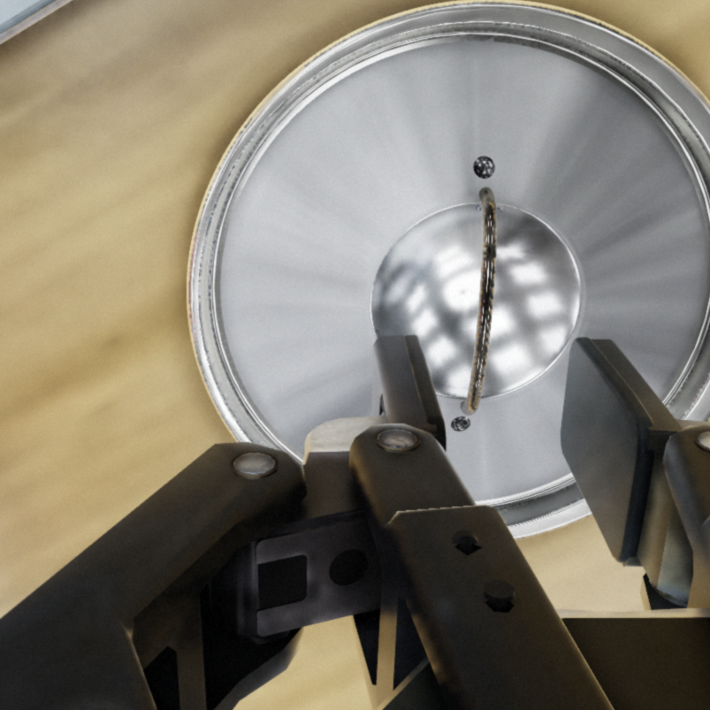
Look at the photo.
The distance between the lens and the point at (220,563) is four inches.
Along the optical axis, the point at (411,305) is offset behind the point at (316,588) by three inches.
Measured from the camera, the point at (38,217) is eight inches away.
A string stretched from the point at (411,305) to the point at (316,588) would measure four inches.
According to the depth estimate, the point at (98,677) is three inches from the camera.
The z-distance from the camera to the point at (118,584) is four inches.
